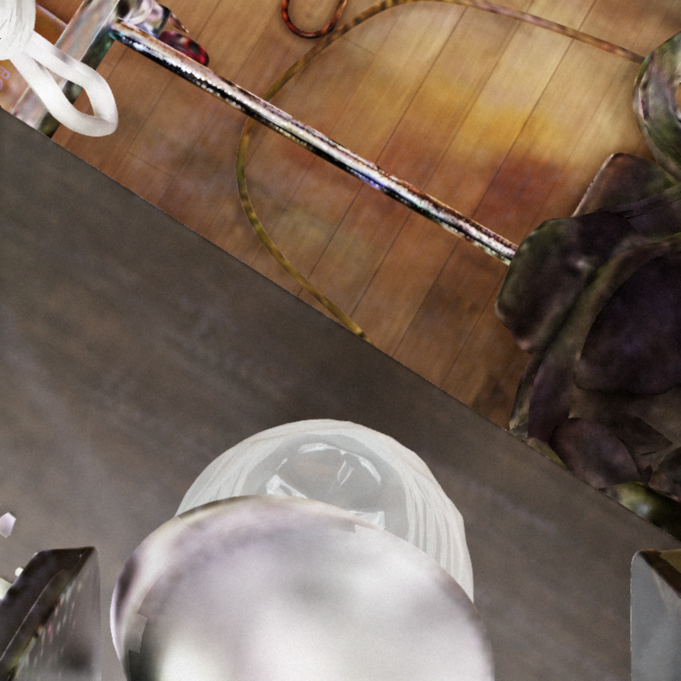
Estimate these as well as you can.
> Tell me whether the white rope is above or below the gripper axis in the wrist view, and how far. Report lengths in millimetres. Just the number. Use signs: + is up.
+80
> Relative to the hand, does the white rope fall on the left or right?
left
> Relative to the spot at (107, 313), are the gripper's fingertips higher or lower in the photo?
lower
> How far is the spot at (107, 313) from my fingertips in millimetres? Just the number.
218
